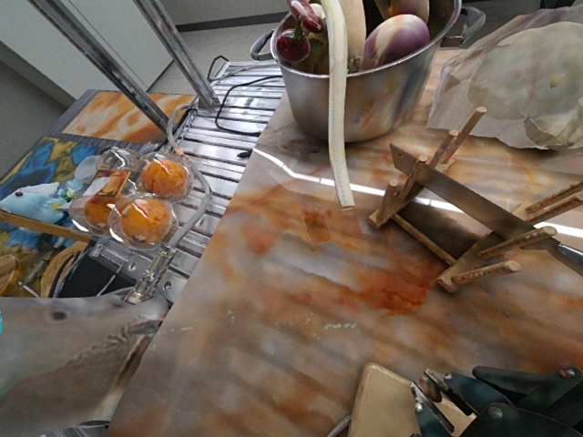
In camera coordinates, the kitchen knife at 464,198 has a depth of 22 cm.
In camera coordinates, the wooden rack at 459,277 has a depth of 22 cm.
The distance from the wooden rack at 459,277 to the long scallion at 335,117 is 23 cm.
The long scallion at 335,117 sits 23 cm from the camera.
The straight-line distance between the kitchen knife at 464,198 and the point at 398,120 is 18 cm.
